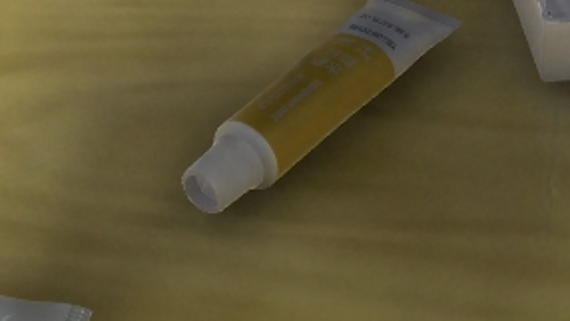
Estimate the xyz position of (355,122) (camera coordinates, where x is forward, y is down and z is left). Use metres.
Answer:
(0.246, -0.007, -0.012)

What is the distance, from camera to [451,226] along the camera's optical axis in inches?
8.80

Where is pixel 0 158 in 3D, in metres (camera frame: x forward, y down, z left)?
(0.245, 0.000, 0.048)

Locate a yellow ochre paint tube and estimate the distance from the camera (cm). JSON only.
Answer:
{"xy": [345, 78], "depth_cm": 23.8}

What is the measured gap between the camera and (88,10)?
0.280 metres

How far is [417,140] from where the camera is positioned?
9.49 inches

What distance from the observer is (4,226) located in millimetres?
231

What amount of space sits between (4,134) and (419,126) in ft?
0.237

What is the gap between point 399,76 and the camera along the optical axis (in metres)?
0.256

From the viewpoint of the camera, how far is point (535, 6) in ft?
0.814

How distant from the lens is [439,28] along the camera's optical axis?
253mm

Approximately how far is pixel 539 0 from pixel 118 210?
81mm

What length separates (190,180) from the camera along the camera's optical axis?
225mm

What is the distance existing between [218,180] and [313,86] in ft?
0.085

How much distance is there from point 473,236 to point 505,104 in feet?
0.115
